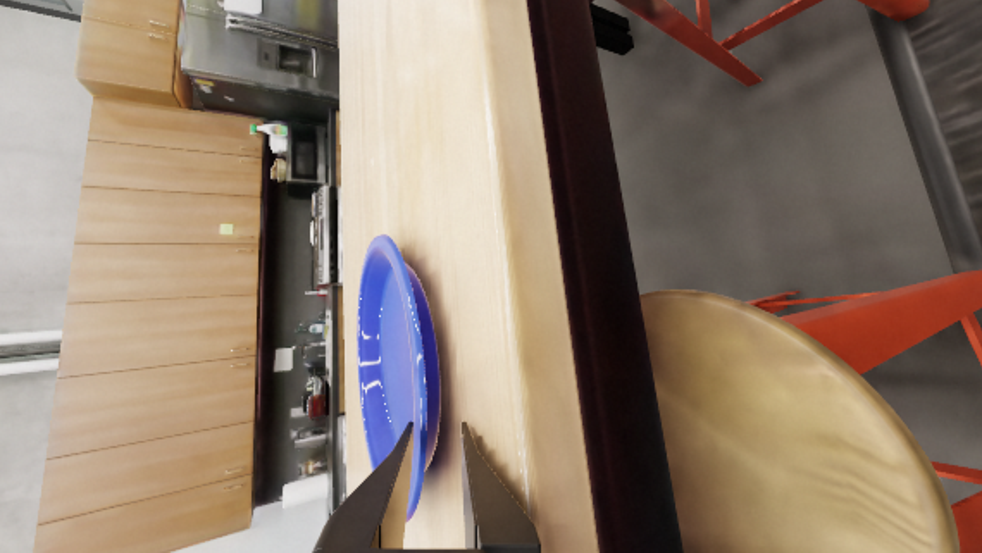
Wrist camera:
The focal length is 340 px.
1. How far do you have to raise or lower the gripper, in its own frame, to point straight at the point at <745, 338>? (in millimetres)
up 13 millimetres
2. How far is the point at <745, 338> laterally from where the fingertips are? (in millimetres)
right 293 millimetres
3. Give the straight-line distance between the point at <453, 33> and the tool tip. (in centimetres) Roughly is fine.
24 centimetres
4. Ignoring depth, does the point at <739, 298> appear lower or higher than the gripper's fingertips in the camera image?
higher
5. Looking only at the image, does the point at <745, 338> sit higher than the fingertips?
yes
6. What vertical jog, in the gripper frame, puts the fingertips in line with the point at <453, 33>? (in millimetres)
up 239 millimetres
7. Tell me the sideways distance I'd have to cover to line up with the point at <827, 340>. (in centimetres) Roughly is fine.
right 37 centimetres
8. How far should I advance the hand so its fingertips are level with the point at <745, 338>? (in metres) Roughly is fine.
0.14 metres
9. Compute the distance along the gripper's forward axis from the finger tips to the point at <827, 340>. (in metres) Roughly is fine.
0.14 metres
